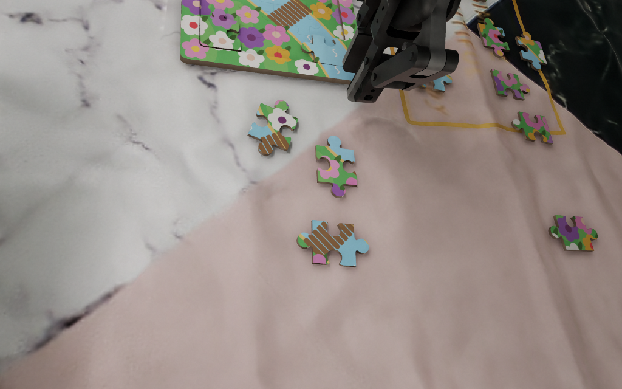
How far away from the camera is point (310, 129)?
34.6cm

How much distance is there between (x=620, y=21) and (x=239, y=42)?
49.2cm

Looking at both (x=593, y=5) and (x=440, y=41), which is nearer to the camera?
(x=440, y=41)

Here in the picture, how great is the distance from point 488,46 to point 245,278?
34.1cm

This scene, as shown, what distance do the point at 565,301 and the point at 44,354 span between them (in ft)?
1.133

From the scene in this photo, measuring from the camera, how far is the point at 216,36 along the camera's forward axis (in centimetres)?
34.8

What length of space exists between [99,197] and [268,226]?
103 millimetres

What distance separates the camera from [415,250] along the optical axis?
32.8 centimetres

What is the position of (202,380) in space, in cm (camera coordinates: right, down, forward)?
(-5.8, 9.9, 24.6)

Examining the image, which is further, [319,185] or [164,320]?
[319,185]

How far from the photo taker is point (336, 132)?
0.351 m

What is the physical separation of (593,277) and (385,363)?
20.3 cm

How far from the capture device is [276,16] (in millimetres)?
382

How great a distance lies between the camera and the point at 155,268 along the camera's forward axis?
0.263 metres

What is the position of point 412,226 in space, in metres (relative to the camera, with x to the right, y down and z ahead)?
(0.074, 0.023, 0.335)

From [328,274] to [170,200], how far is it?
0.110 m

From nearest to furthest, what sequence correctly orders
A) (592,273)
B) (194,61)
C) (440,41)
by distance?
(440,41)
(194,61)
(592,273)

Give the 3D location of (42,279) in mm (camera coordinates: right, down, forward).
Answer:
(-144, 46, 247)

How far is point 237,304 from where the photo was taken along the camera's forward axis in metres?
0.270

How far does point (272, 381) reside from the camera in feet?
0.844

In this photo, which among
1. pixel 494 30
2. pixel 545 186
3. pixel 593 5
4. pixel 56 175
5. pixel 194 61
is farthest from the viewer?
pixel 593 5

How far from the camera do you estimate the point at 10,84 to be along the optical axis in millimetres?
281

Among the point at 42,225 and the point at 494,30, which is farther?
the point at 494,30
